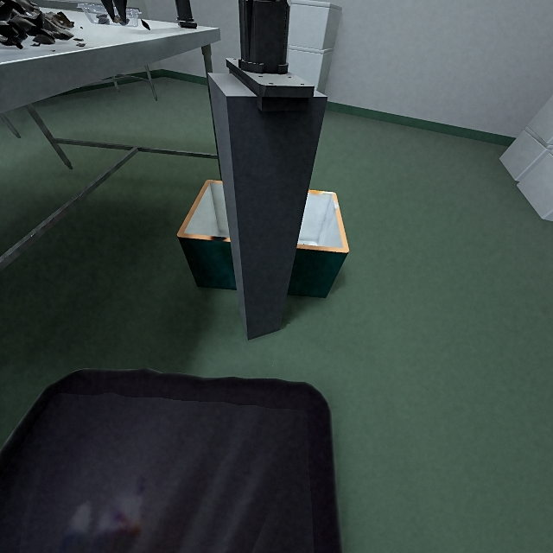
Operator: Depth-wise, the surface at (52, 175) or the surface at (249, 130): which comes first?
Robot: In the depth comparison of the surface at (52, 175) and the surface at (249, 130), the closer one is the surface at (249, 130).
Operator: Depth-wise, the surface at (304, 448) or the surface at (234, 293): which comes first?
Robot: In the depth comparison of the surface at (304, 448) and the surface at (234, 293), the closer one is the surface at (304, 448).
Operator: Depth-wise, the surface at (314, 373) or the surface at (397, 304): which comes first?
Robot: In the depth comparison of the surface at (314, 373) and the surface at (397, 304), the closer one is the surface at (314, 373).
